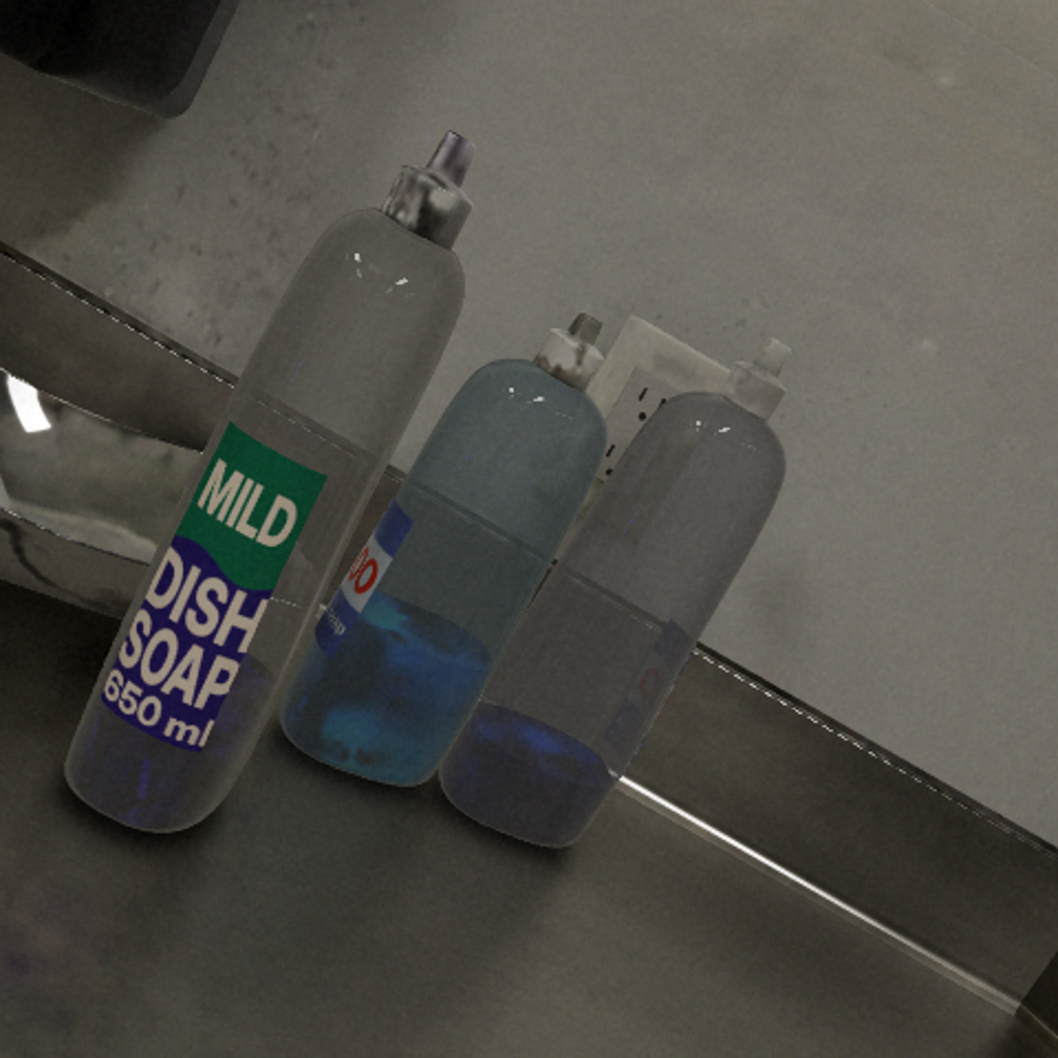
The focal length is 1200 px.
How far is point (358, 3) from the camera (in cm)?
65.8
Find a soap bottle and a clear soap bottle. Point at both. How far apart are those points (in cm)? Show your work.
Soap bottle: at (679, 521), depth ≈ 54.2 cm
Clear soap bottle: at (274, 472), depth ≈ 40.0 cm
Difference across the image ≈ 14.7 cm
Depth difference = 54.2 - 40.0 = 14.2 cm
Straight-line distance = √(difference across the image² + depth difference²) = √(14.7² + 14.2²) = 20.4 cm
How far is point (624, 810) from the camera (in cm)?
68.4
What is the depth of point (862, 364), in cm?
67.0
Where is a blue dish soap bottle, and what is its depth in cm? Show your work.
Location: (415, 640)
Edges: (372, 533), (522, 612)
Apparent span = √((522 - 372)² + (612 - 533)²) = 170 px
Real span ≈ 7.7 cm
Depth = focal length · real span / apparent span = 1200 · 7.7 / 170 = 54.4 cm
